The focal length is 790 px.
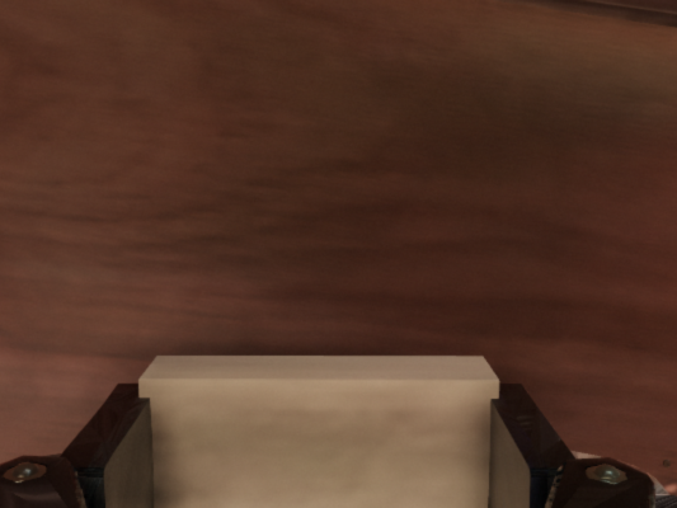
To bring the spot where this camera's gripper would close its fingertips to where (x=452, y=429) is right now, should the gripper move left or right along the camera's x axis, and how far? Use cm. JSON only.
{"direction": "right", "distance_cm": 2.3}

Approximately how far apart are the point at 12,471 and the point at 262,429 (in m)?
0.045

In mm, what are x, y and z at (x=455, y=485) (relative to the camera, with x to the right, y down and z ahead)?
(20, 39, 135)

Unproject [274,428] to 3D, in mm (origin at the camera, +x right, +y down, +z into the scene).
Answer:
(-11, 29, 133)

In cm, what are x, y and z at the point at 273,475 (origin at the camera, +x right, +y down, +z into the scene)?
(-1.1, 3.8, 13.4)

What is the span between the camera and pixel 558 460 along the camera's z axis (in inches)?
4.28

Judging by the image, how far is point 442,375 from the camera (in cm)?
13.4

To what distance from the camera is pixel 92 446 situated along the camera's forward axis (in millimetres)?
112

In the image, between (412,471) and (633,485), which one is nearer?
(633,485)

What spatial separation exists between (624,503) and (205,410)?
69mm

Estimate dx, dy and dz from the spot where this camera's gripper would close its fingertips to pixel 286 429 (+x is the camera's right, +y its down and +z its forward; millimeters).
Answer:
(-5, -2, -15)

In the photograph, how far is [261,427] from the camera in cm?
13.3

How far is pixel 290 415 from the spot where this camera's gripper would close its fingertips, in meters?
0.017

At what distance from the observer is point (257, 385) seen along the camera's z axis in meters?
0.131

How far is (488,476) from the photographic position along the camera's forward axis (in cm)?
13.5

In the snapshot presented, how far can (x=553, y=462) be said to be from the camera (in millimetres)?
108

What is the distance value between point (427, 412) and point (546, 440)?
0.075 feet

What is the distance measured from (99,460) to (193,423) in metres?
0.026

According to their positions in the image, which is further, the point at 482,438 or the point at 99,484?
the point at 482,438

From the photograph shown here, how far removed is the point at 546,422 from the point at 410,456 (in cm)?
2.4

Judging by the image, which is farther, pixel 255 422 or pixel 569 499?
pixel 255 422

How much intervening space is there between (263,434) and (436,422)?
0.095 feet

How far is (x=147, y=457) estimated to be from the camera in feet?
0.422

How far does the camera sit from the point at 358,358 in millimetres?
143
